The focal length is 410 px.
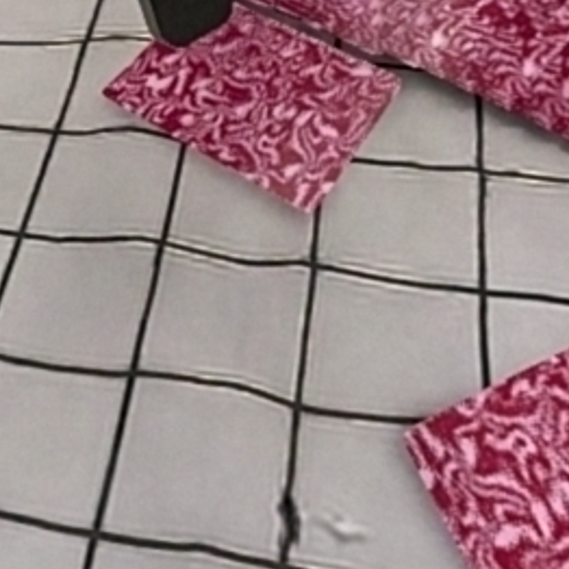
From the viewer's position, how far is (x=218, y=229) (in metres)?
0.12

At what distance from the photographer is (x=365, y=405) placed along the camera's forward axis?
114 mm

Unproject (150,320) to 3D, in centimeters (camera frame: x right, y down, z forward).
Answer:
(-4.2, 0.8, 11.9)

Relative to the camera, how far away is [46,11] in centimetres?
14.6

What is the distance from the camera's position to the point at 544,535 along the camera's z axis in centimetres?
10.7

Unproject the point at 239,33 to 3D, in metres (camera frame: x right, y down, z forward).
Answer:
(-0.019, -0.094, 0.141)

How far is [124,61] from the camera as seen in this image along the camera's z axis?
0.14 metres

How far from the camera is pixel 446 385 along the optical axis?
115mm

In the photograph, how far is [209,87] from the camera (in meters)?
0.14

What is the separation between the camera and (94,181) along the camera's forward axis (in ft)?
0.42

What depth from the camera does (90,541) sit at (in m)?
0.10

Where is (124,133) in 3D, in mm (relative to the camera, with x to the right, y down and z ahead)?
(-58, -55, 133)
